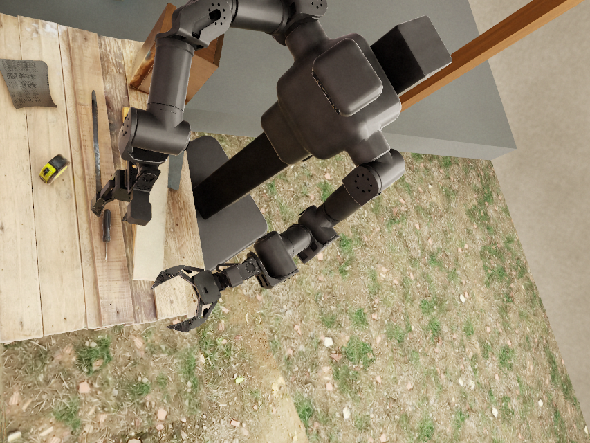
Out of the spot at (97, 439) and the dark steel file near (97, 171), the one further from the camera is the spot at (97, 439).
The z-distance from the camera to the brown wooden plank near (111, 314) is 118cm.
The camera is separated from the grey sandpaper sheet near (34, 79) by 125cm.
Of the spot at (351, 116) and the spot at (341, 293), the one nearer the lens is the spot at (351, 116).
Checking the spot at (191, 418) against the spot at (253, 293), the one with less depth is the spot at (191, 418).
The distance of the brown wooden plank near (111, 314) from the dark steel file near (97, 171) is about 39cm.
The picture puts the spot at (286, 442) at a depth of 241cm.
As far as I can tell, the spot at (287, 400) is 249cm from the camera.
